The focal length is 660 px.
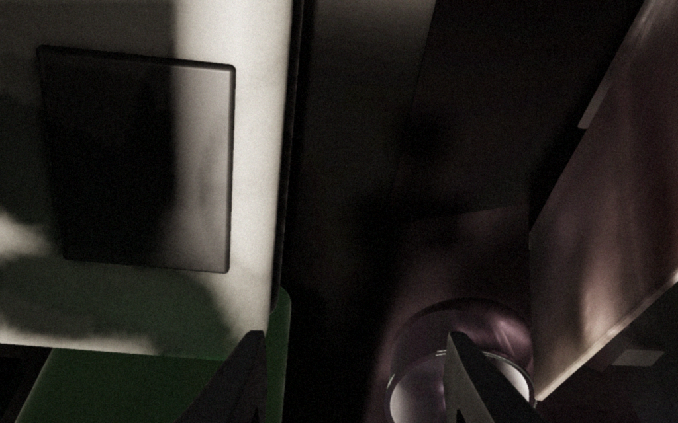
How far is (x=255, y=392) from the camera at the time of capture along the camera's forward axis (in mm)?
117

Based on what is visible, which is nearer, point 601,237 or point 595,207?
point 601,237

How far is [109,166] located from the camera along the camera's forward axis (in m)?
0.547

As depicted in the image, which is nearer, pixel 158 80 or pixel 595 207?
pixel 158 80

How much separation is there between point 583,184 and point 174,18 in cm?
41.4

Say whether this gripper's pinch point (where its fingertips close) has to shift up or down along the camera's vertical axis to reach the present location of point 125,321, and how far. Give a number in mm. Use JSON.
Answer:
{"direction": "down", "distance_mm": 79}

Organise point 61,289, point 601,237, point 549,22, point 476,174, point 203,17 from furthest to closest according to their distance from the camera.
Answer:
1. point 476,174
2. point 549,22
3. point 61,289
4. point 601,237
5. point 203,17

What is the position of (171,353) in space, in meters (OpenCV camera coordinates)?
(-0.170, 0.144, 0.673)

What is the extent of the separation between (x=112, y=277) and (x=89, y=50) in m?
0.219

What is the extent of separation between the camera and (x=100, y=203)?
0.567 m

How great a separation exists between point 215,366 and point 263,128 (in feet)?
0.971

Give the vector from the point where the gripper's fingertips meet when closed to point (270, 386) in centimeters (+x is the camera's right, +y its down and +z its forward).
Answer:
(-7.6, 15.8, 57.0)

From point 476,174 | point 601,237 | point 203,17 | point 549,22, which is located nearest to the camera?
point 203,17

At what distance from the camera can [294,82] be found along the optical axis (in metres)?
0.623

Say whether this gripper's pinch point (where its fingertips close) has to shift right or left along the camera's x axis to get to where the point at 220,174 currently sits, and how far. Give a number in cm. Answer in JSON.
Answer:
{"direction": "left", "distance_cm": 10.2}

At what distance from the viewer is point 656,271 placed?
406 mm

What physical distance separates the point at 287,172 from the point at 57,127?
228 millimetres

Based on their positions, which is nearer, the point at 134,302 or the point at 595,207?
the point at 595,207

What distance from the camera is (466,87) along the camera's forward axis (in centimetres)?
72.1

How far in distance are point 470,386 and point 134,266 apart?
53.6 cm

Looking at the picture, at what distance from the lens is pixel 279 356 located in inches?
29.52

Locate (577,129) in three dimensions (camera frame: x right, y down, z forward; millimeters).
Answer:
(269, -92, 748)

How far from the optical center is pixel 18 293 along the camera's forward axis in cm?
62.7

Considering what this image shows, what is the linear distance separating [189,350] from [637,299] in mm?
430

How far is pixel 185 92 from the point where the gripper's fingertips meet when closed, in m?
0.416

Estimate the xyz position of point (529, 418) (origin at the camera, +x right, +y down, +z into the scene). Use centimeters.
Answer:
(2.8, 3.0, 9.6)

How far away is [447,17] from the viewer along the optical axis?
0.681 meters
